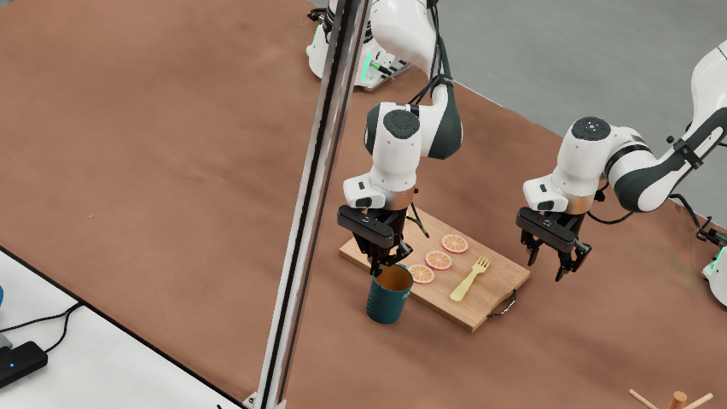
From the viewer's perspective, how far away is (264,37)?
4281 millimetres

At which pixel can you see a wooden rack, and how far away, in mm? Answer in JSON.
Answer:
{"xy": [677, 400], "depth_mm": 3131}

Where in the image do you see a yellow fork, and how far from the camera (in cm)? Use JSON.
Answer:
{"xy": [479, 269], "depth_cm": 373.1}

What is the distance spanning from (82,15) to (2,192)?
0.684 m

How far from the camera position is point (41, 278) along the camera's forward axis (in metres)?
3.509

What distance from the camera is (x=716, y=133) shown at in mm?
3310

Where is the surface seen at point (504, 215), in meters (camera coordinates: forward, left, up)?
(3.921, -0.304, -0.024)

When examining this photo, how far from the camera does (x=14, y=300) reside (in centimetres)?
345.0

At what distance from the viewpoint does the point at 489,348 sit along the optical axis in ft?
11.750

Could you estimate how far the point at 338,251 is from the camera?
3727 mm

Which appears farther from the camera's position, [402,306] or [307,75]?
[307,75]

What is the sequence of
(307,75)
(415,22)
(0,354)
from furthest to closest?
(307,75)
(415,22)
(0,354)

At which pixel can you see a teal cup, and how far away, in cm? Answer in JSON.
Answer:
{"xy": [382, 295], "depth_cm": 352.6}

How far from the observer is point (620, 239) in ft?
12.897

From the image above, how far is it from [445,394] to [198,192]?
0.714 m

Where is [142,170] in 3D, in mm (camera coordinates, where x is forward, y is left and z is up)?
(3814, 465, 72)

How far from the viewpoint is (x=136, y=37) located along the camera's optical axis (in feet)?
13.740

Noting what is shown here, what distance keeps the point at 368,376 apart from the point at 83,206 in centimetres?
70.2

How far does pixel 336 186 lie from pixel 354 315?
1.323 ft

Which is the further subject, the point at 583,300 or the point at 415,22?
the point at 583,300

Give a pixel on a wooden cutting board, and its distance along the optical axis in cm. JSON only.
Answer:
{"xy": [462, 314], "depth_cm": 361.8}
